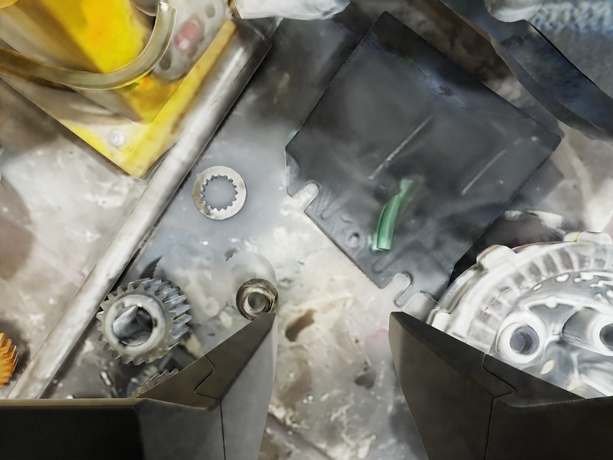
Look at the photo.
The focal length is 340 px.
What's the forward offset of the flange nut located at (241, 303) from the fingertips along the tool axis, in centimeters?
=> 5.4cm
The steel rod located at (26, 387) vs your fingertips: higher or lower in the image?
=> lower
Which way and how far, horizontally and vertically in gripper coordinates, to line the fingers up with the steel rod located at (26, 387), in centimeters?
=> 14.1cm to the left, 5.3cm down
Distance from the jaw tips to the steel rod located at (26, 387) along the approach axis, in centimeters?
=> 3.9cm
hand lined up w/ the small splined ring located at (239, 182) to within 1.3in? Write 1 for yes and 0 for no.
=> 0
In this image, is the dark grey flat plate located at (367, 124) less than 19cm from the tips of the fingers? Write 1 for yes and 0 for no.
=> 1
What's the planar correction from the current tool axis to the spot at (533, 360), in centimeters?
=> 8.8cm to the right, 3.1cm down
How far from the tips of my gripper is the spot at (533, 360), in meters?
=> 0.097m
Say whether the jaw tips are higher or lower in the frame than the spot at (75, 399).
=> higher
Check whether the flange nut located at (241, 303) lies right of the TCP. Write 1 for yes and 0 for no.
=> 0
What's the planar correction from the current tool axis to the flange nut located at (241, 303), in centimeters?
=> 4.1cm to the left, 1.7cm down
